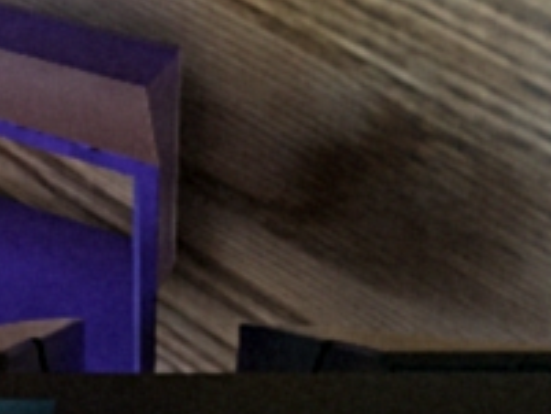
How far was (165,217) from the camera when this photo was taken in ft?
0.69

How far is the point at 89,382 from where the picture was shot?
3.20 inches

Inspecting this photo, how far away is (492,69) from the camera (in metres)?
0.18

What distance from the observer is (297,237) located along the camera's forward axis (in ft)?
0.70

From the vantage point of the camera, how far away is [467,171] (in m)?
0.19
